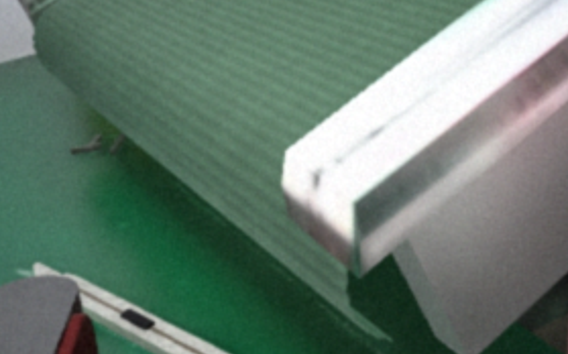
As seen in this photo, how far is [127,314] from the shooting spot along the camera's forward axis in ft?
1.321

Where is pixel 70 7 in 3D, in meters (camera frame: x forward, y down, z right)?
(0.604, -0.116, -0.145)

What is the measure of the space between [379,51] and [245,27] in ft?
0.348

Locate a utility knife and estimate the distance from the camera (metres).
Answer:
(143, 326), 0.392 metres

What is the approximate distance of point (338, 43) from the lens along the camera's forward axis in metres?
0.387

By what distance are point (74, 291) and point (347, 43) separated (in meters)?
0.229

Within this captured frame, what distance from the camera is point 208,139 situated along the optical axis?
0.382 metres

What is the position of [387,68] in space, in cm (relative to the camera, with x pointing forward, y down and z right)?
(35.1, -4.5, 4.3)

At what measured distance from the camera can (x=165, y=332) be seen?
0.388 metres

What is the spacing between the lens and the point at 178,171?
0.421 meters

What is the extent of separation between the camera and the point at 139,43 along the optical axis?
493 millimetres

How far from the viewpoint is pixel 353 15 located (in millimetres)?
402

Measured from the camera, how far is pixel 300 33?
16.22 inches
